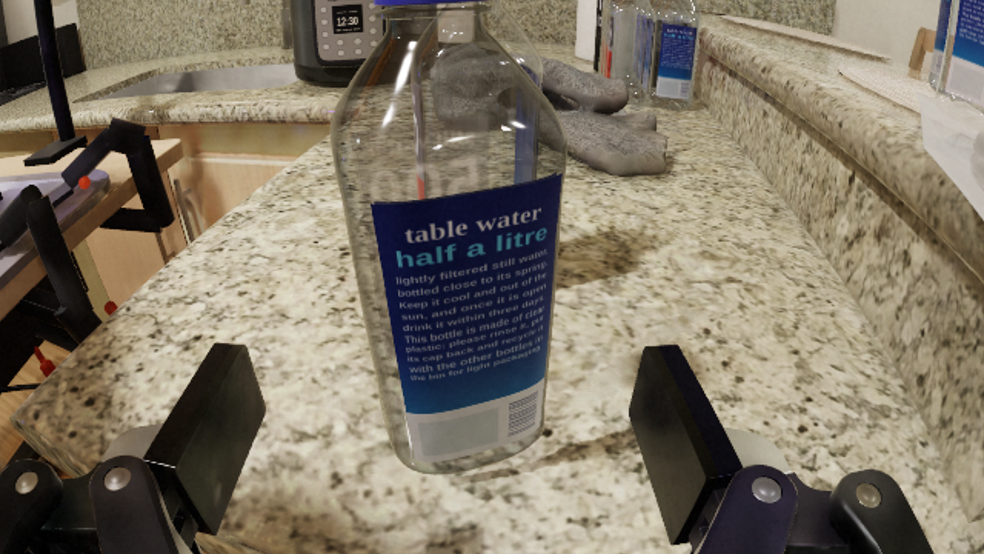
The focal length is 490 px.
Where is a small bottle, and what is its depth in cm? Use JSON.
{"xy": [485, 277], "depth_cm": 12.6}
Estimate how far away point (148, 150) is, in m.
0.431
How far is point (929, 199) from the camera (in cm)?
16.7
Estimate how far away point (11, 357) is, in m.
0.334
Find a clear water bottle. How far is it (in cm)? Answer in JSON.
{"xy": [967, 56], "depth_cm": 19.8}
